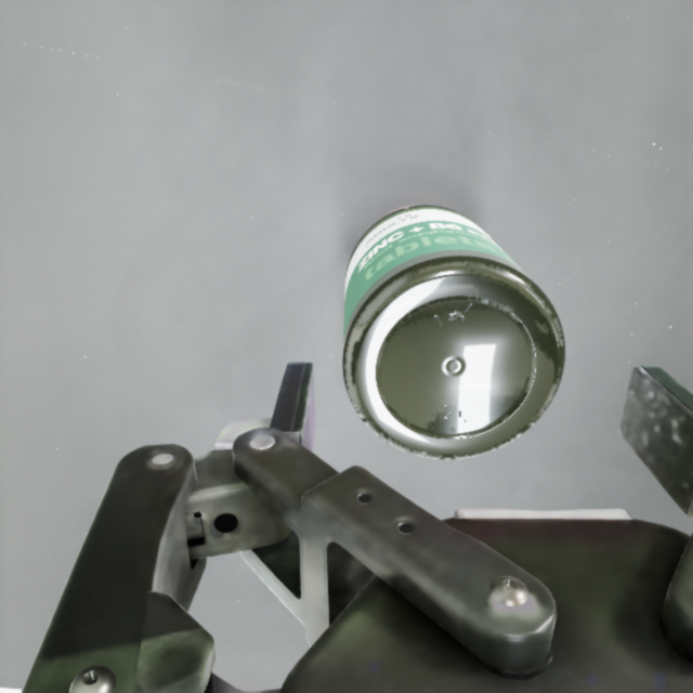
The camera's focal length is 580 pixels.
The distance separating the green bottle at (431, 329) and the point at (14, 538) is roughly 30 cm.
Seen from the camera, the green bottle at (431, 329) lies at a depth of 16 cm.
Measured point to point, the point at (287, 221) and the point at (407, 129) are 7 cm apart.
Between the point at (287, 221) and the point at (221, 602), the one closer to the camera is the point at (287, 221).
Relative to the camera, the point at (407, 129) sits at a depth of 25 cm.
